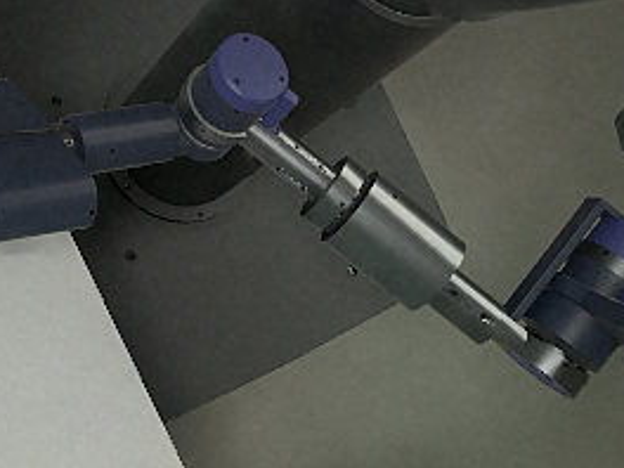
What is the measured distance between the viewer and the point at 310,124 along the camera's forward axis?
1163 millimetres

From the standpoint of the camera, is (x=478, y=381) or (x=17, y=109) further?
(x=478, y=381)

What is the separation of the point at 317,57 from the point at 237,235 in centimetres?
49.2

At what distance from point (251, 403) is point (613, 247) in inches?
36.75

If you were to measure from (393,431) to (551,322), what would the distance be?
96.2 centimetres

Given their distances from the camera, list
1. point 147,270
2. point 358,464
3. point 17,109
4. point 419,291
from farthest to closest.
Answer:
point 358,464, point 147,270, point 419,291, point 17,109

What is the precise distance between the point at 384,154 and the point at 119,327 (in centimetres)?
41.2

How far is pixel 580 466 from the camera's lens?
207.1 cm

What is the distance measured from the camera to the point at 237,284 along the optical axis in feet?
4.788

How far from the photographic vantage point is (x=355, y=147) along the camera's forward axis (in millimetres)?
1562

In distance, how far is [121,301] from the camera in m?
1.399

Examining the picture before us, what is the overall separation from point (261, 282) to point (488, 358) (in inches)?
26.96

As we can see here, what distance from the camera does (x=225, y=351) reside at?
1.436 meters

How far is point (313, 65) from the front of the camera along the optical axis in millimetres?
1024

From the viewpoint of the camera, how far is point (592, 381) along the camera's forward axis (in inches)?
83.28

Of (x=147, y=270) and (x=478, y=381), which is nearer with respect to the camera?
(x=147, y=270)

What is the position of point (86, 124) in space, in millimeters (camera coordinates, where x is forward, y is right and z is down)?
(931, -169, -82)

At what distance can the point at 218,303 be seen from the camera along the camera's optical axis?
1445 mm

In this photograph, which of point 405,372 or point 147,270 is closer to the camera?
point 147,270

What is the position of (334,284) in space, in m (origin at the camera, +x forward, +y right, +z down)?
(1.510, 0.027, 0.062)

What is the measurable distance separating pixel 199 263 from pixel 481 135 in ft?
2.694

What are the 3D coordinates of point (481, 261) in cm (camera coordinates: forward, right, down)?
(207.6, 27.9, 4.6)

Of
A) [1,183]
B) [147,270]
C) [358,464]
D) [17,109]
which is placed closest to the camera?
[1,183]
